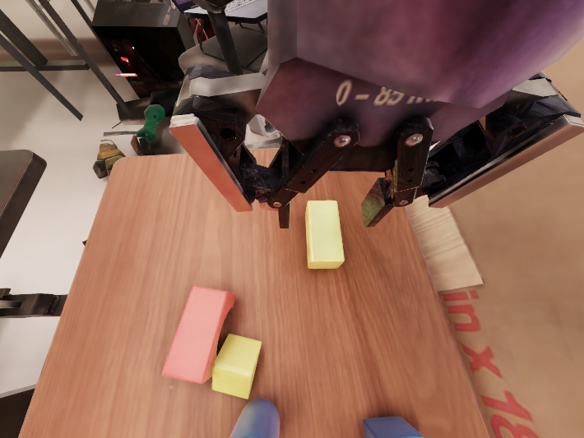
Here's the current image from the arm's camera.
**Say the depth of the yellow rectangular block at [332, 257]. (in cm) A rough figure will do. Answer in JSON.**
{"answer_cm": 17}

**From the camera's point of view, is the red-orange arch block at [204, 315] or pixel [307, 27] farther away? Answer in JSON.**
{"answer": "red-orange arch block at [204, 315]"}

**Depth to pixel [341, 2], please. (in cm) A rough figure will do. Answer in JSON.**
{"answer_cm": 3}

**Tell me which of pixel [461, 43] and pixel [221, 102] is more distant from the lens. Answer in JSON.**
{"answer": "pixel [221, 102]"}

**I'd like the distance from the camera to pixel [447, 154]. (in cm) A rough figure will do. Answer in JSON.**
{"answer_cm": 12}

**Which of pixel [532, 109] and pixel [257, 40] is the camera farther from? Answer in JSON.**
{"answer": "pixel [257, 40]"}

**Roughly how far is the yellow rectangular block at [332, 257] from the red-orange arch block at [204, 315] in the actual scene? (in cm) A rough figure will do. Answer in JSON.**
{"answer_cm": 11}

